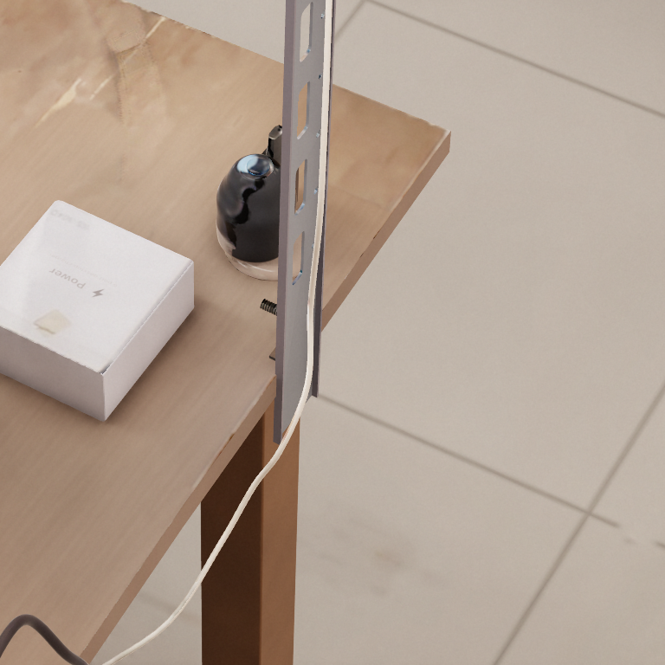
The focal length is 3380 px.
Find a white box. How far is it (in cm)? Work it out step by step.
Position in the image: (78, 274)
Opposite edges: (39, 391), (117, 226)
Span in the image = sqrt((117 - 39)^2 + (391 - 226)^2) = 183 px
Actual span: about 9.3 cm
Distance from the camera = focal length * actual span / span in the image = 3380 * 9.3 / 183 = 171.8 cm
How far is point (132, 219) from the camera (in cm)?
175.9
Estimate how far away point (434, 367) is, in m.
2.641
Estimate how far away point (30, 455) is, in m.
1.661
